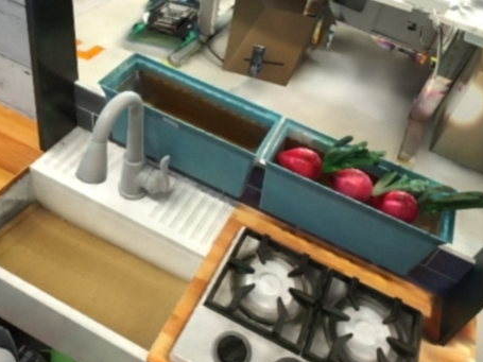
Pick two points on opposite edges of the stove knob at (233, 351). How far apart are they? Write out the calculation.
Real size: about 3.7 cm
Edge pixels: (216, 351), (247, 351)
Size in pixels = 247 - 216 = 31 px
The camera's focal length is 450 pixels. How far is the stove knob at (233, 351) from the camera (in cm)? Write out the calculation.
Distance = focal length * real size / size in pixels = 450 * 3.7 / 31 = 53.7 cm
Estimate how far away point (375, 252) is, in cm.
63.5
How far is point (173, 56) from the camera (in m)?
1.958
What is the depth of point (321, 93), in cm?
202.3
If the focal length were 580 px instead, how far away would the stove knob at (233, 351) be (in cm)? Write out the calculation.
Distance = focal length * real size / size in pixels = 580 * 3.7 / 31 = 69.2 cm
